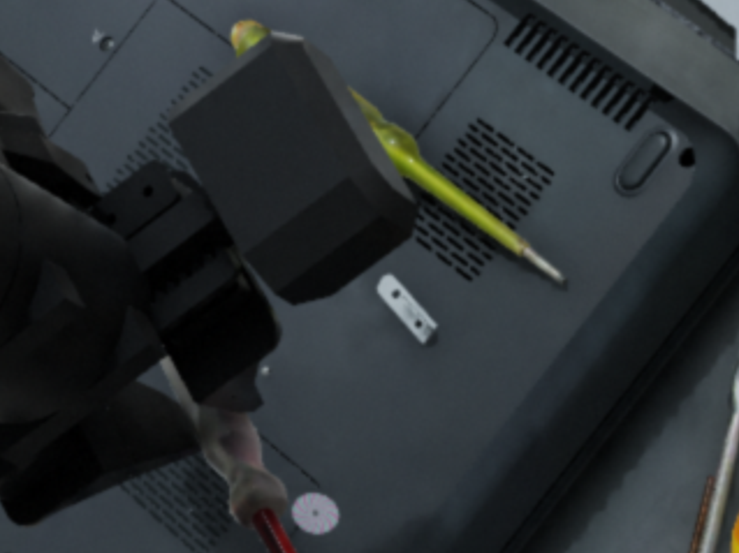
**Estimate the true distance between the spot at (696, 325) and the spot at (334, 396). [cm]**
10.4

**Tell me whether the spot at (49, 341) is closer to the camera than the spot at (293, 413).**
Yes.

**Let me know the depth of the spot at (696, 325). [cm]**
108.2

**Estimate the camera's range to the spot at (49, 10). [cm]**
119.7

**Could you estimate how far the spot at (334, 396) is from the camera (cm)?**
108.7

